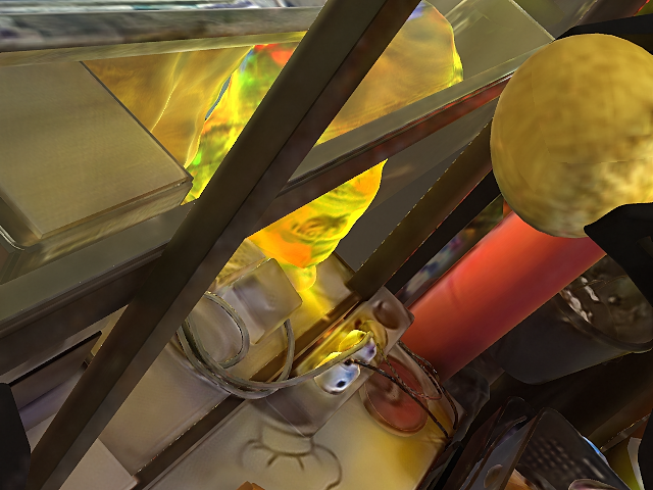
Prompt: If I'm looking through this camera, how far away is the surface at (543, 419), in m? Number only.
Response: 0.811

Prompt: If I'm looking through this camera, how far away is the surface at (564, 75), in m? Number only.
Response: 0.186

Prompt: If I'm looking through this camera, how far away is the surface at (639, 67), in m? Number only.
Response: 0.183

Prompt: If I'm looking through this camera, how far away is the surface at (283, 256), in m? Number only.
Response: 0.746

